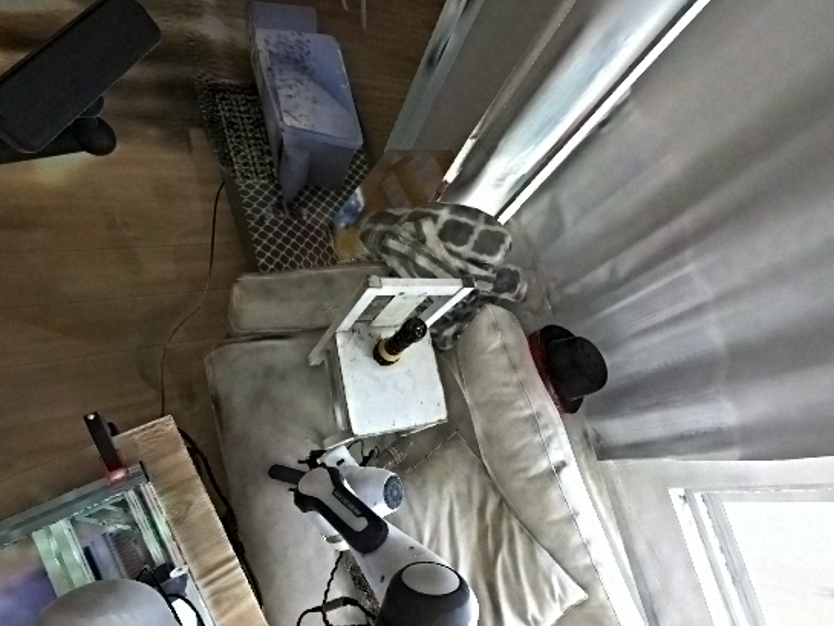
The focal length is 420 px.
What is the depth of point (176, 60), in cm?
180.8
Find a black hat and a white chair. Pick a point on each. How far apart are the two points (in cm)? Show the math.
Black hat: at (574, 371), depth ≈ 113.0 cm
White chair: at (386, 403), depth ≈ 105.6 cm
Gap across the image ≈ 49.8 cm
Depth gap = 113.0 − 105.6 = 7.4 cm
Total distance = √(gap across the image² + depth gap²) = √(49.8² + 7.4²) = 50.3 cm
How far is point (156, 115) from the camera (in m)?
1.707
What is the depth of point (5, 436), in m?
1.246
